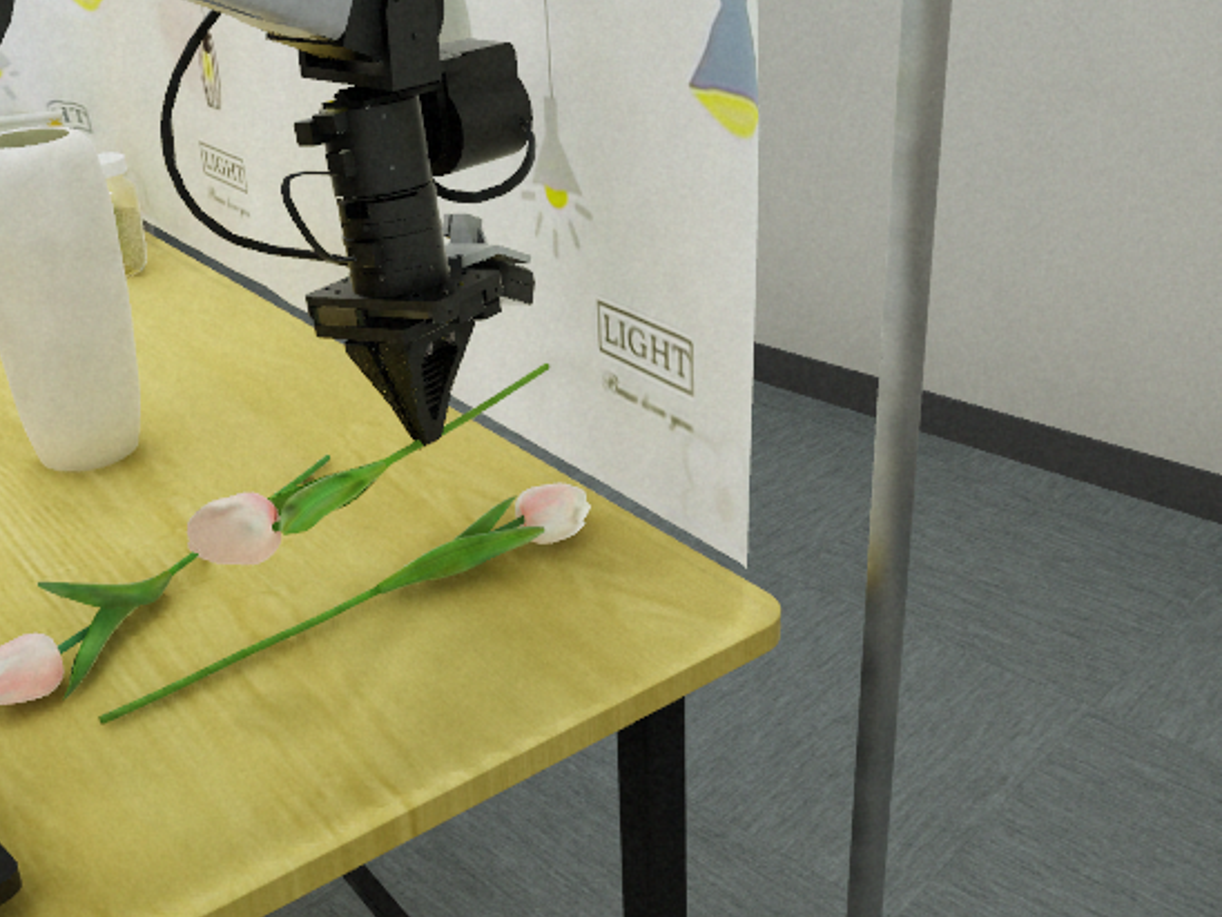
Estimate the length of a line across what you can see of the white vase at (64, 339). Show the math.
Actual size: about 24.7 cm
Edge pixels: (22, 129), (91, 470)
Size in pixels = sqrt((91 - 22)^2 + (470 - 129)^2) = 348 px
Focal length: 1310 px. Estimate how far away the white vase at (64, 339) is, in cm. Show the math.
Depth = focal length * actual size / size in pixels = 1310 * 24.7 / 348 = 93.0 cm
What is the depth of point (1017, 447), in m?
2.397
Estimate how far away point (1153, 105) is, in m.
2.036
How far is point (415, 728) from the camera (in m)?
0.673
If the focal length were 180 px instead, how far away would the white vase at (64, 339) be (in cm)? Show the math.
Depth = focal length * actual size / size in pixels = 180 * 24.7 / 348 = 12.8 cm
